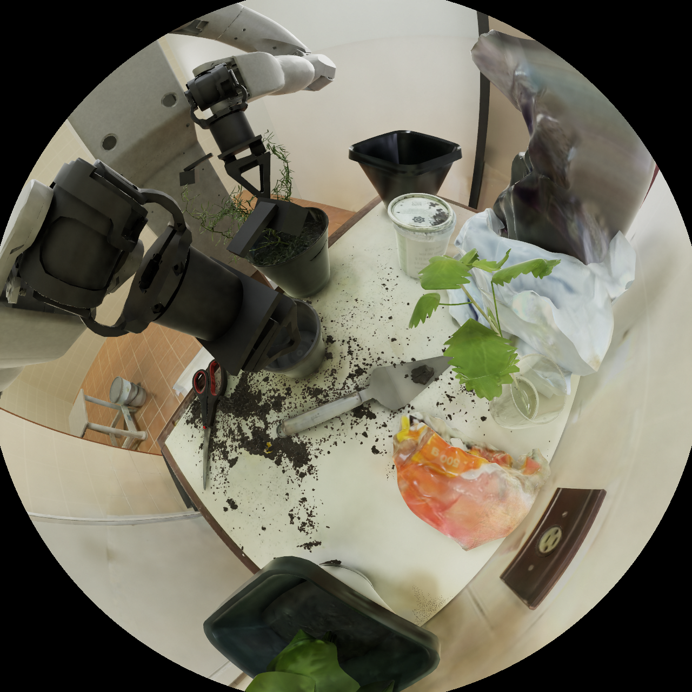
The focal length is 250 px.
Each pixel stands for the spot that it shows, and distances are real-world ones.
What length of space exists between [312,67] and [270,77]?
19.6 centimetres

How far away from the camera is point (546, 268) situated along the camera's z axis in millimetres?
124

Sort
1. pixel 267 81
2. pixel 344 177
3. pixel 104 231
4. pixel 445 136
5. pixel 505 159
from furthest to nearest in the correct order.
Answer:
1. pixel 344 177
2. pixel 445 136
3. pixel 505 159
4. pixel 267 81
5. pixel 104 231

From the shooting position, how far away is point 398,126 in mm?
998

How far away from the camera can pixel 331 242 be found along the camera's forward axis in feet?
1.517

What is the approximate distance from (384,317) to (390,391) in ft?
0.378

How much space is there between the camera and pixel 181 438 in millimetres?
344

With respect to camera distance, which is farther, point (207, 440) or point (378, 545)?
point (207, 440)

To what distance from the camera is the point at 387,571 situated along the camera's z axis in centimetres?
21.6

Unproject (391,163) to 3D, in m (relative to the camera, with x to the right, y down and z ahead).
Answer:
(0.069, -0.280, 0.306)

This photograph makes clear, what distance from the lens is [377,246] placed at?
43.5cm

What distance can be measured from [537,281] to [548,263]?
0.214ft

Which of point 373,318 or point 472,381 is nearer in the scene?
point 472,381

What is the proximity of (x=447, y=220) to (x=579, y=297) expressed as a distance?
0.193 meters

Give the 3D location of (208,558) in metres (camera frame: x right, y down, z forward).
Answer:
(-0.593, 0.917, 0.674)

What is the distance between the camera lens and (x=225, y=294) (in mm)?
150

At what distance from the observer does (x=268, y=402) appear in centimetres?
34.5
